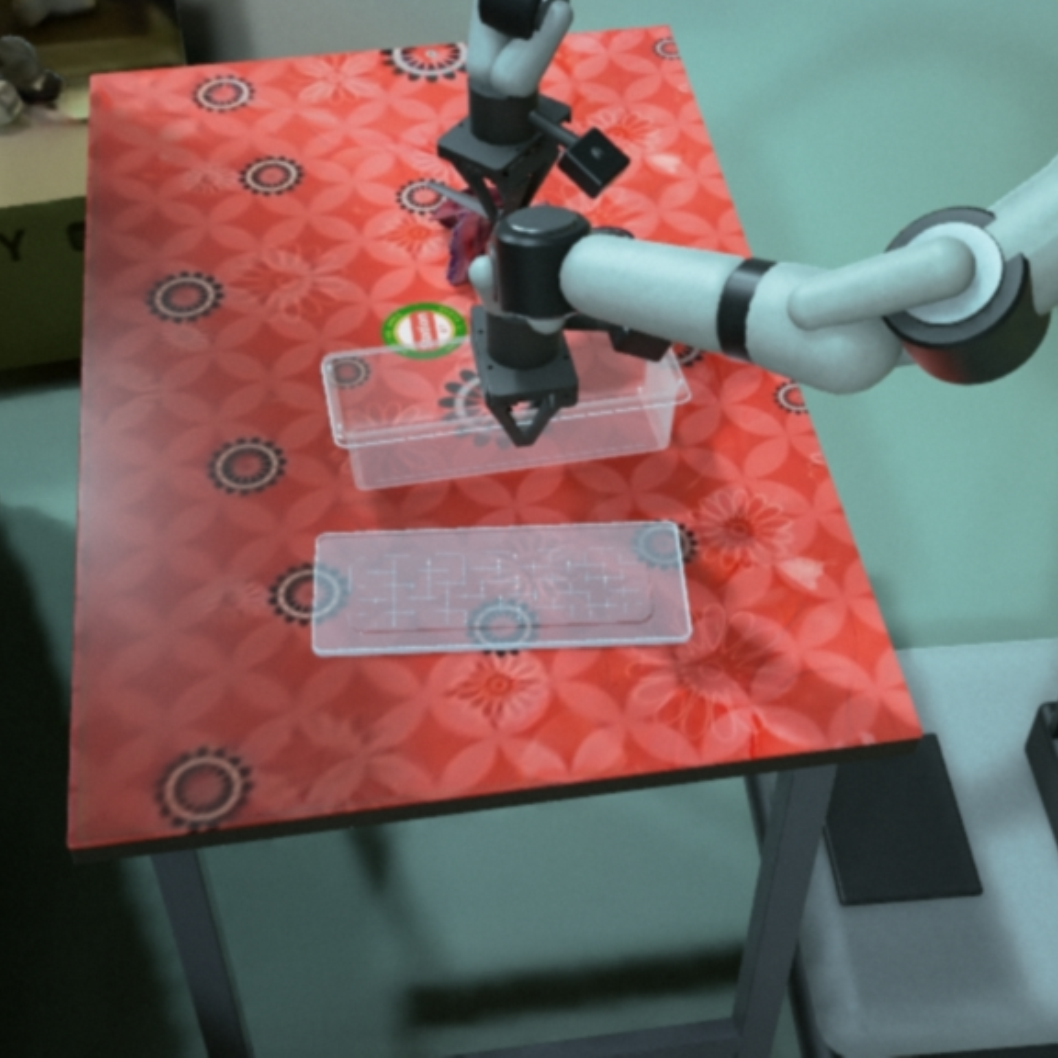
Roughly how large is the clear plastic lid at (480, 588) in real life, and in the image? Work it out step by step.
Physical span ≈ 28.9 cm
Opposite edges: (314, 595), (684, 581)
Span in pixels = √((684 - 314)² + (595 - 581)²) = 370 px
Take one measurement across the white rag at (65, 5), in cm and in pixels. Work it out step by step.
Physical span ≈ 12.6 cm
Opposite edges: (12, 5), (95, 5)
Span in pixels = 95 - 12 = 83 px
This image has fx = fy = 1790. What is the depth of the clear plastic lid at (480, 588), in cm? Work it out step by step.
Depth = focal length · physical span / span in pixels = 1790 · 28.9 / 370 = 139.8 cm
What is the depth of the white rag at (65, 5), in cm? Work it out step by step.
Depth = focal length · physical span / span in pixels = 1790 · 12.6 / 83 = 271.7 cm
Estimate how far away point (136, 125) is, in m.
1.81
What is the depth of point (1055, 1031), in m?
1.78
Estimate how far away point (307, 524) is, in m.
1.44
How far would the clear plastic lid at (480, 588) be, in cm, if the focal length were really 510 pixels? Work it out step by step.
Depth = focal length · physical span / span in pixels = 510 · 28.9 / 370 = 39.8 cm
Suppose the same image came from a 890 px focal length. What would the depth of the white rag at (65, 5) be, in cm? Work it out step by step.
Depth = focal length · physical span / span in pixels = 890 · 12.6 / 83 = 135.1 cm
